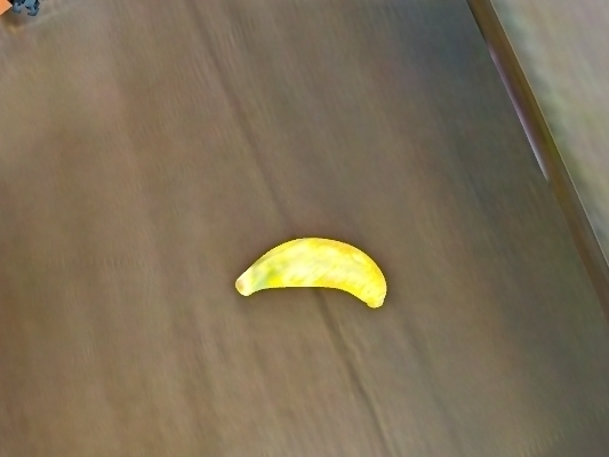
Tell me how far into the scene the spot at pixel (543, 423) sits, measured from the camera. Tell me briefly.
I'd estimate 28 centimetres.
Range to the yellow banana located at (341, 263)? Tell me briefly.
That's 27 centimetres.
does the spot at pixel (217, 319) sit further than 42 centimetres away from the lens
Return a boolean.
false
